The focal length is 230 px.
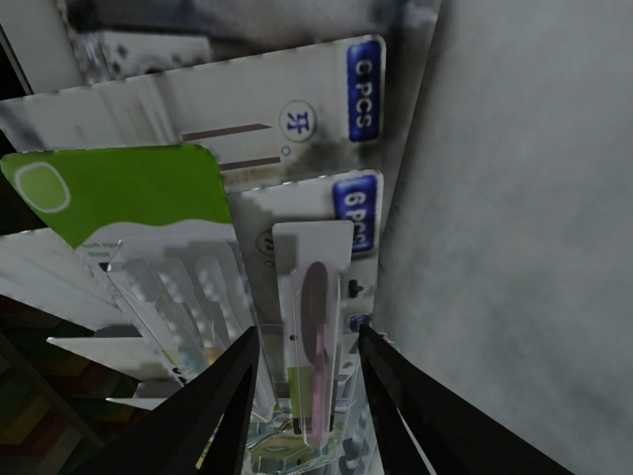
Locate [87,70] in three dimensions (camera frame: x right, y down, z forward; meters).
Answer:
(-0.154, -0.111, 0.148)

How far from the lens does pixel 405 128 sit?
165mm

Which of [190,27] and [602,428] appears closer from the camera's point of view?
[602,428]

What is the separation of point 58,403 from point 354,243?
1.877 m

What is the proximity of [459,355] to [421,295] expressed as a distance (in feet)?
0.140

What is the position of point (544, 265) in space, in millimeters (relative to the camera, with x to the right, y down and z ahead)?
(73, 9, 79)

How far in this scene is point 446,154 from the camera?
0.135 metres

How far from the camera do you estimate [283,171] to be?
6.11 inches

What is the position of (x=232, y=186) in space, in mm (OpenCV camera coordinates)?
(-60, -35, 158)

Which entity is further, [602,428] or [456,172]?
[456,172]

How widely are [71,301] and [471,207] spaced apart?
248 mm

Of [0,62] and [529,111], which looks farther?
[0,62]

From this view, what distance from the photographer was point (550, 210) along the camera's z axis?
0.258 ft

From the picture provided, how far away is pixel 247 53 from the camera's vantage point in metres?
0.140

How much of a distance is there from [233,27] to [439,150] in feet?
0.457

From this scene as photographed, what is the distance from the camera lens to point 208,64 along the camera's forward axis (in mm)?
125

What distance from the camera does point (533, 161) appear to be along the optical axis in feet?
0.279

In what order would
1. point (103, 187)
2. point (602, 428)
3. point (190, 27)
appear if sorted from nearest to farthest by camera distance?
1. point (602, 428)
2. point (103, 187)
3. point (190, 27)

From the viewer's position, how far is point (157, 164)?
8.3 cm

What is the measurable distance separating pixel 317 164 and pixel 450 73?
3.46 inches

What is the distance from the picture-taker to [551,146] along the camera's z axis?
0.261 ft

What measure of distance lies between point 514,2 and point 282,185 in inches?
4.53

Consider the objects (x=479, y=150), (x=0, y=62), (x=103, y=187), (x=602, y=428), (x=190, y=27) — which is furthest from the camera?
(x=0, y=62)
